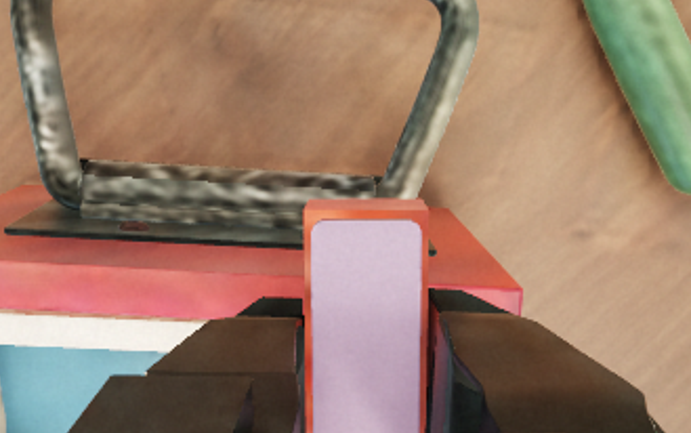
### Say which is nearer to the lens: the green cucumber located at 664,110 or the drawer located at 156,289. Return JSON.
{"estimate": "drawer"}

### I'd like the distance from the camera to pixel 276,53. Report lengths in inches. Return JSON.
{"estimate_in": 8.7}

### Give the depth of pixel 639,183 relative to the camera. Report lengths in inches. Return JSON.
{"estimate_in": 9.0}

